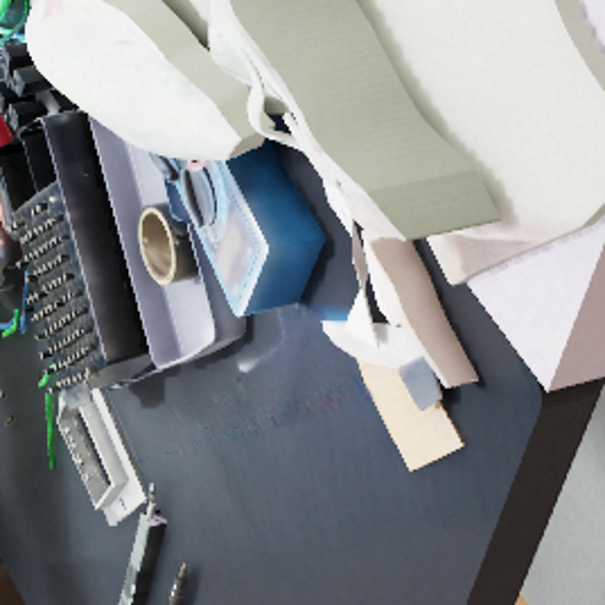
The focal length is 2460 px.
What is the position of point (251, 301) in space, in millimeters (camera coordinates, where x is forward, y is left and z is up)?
(1234, 25, 1)

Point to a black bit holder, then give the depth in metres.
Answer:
(37, 179), 1.418 metres

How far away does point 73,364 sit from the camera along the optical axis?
141.9cm

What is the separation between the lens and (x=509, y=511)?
1126mm

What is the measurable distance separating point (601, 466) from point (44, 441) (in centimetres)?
67.4

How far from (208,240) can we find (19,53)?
23.8cm

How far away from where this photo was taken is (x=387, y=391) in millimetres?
1189

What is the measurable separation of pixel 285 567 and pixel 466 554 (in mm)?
196

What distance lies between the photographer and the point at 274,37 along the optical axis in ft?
3.553

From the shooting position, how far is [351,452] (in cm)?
124.0

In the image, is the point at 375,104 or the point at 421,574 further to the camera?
the point at 421,574

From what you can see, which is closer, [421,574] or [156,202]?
[421,574]

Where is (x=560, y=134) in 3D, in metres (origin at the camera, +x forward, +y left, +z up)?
(1.001, -0.105, 0.068)

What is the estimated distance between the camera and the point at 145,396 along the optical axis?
1.453 meters

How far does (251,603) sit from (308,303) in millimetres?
218

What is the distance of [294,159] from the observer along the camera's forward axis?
1228 mm

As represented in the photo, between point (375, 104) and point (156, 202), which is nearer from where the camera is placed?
point (375, 104)

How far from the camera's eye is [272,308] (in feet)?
4.096
